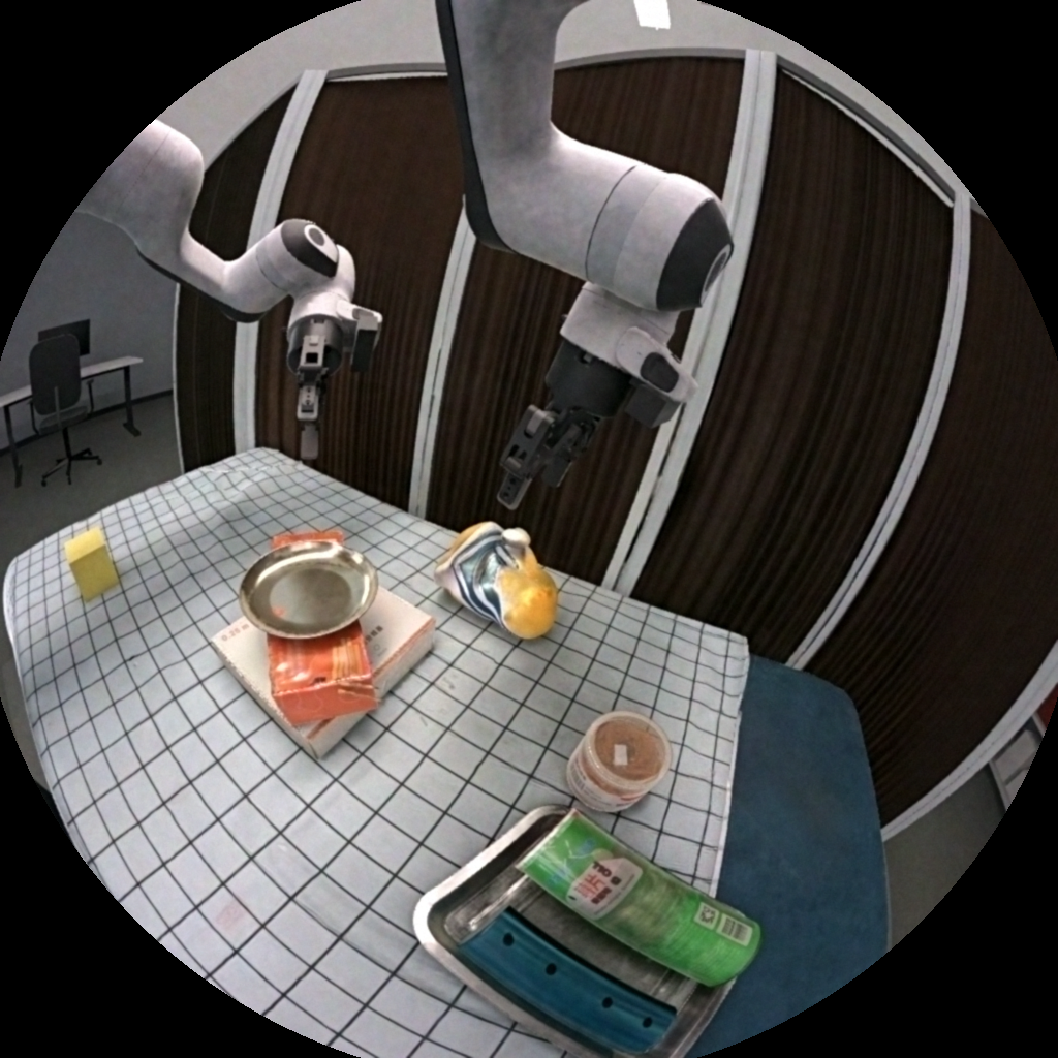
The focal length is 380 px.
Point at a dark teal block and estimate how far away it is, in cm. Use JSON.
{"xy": [511, 955], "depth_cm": 13.4}
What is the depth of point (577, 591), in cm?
58.5
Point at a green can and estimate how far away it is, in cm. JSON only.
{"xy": [668, 908], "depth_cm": 15.8}
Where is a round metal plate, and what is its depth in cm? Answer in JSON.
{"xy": [342, 586], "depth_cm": 33.9}
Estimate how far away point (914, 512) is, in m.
0.456
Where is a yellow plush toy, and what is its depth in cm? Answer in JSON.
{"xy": [492, 585], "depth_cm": 44.5}
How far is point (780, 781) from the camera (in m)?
0.323
